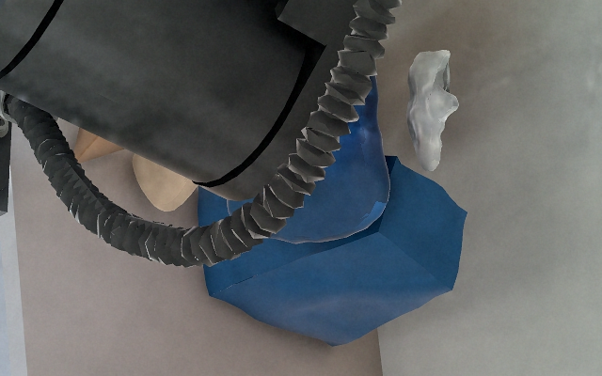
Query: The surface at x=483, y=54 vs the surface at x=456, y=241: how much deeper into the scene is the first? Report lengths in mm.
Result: 128mm
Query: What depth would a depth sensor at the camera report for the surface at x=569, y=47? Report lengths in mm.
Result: 841mm
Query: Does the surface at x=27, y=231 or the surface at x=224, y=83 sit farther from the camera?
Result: the surface at x=27, y=231
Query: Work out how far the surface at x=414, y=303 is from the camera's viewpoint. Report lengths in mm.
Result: 802mm
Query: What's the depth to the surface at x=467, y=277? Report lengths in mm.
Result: 889mm
